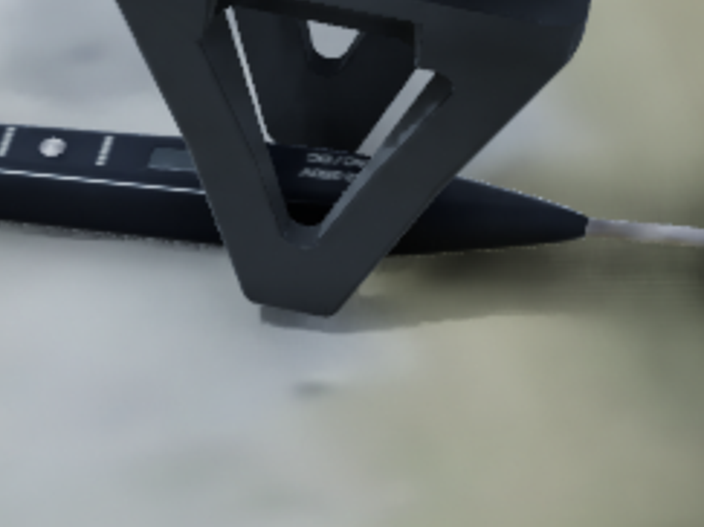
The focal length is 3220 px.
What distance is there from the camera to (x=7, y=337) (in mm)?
495

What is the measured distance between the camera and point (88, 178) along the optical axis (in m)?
0.508

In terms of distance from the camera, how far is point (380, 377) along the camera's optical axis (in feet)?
1.605

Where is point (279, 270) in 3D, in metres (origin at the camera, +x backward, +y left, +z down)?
(-0.487, 0.011, 0.001)

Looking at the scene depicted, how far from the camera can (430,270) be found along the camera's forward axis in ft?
1.677

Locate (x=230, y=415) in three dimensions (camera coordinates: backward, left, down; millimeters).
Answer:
(-481, 18, 23)

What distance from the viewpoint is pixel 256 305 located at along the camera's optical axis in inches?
19.79

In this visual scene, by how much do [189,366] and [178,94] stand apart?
50 mm

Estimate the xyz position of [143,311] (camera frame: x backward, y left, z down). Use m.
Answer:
(-0.501, 0.032, 0.007)

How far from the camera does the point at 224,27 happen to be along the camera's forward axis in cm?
46.2

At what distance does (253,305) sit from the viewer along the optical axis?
0.503 metres

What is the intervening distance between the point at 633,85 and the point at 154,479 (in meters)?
0.131

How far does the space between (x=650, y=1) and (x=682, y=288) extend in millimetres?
84

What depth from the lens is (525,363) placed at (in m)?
0.493

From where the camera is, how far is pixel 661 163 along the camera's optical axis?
0.536m
